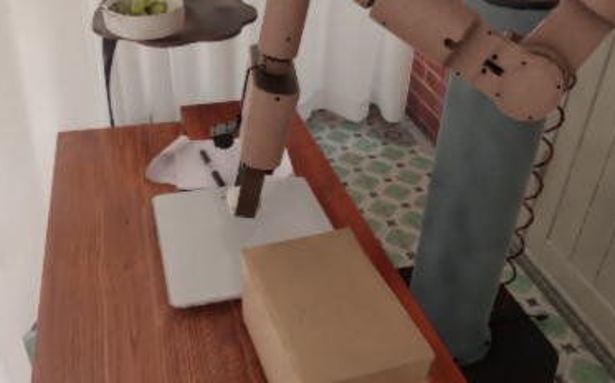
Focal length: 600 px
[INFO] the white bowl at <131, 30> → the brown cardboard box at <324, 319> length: 80.1cm
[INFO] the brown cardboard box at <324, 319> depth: 64.4cm
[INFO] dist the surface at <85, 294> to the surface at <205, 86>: 123.2cm
